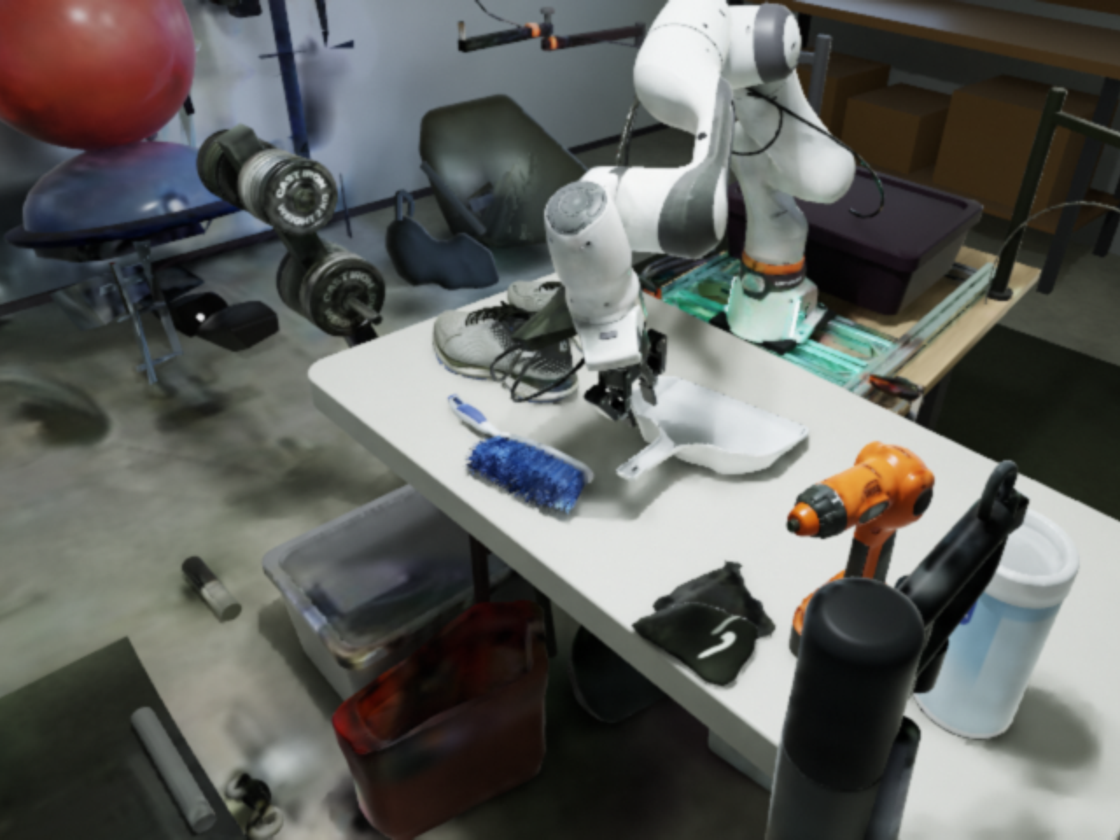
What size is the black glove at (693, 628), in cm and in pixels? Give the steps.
Real size ~ 10.6 cm
Edges: (664, 609), (745, 662)
Apparent size = sqrt((745 - 664)**2 + (662 - 609)**2) = 97 px
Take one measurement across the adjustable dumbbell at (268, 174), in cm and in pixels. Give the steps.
Real size ~ 12.3 cm
Edges: (253, 215), (279, 148)
Apparent size = sqrt((279 - 253)**2 + (215 - 148)**2) = 72 px
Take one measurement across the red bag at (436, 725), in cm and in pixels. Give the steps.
Real size ~ 38.4 cm
Edges: (350, 770), (549, 668)
Apparent size = sqrt((549 - 350)**2 + (770 - 668)**2) = 224 px
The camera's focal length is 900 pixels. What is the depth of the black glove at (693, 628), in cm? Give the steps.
Distance = focal length * real size / apparent size = 900 * 10.6 / 97 = 98.4 cm
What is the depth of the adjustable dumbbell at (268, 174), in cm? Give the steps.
Distance = focal length * real size / apparent size = 900 * 12.3 / 72 = 153.8 cm
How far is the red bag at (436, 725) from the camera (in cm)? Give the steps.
Distance = focal length * real size / apparent size = 900 * 38.4 / 224 = 154.3 cm
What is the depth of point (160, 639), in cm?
206.3
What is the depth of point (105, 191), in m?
2.270
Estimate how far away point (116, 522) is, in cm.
238.0
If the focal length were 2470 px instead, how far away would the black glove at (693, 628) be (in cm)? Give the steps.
Distance = focal length * real size / apparent size = 2470 * 10.6 / 97 = 269.9 cm
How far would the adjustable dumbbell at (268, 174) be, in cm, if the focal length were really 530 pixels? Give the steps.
Distance = focal length * real size / apparent size = 530 * 12.3 / 72 = 90.5 cm
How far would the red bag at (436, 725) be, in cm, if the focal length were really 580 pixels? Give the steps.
Distance = focal length * real size / apparent size = 580 * 38.4 / 224 = 99.4 cm
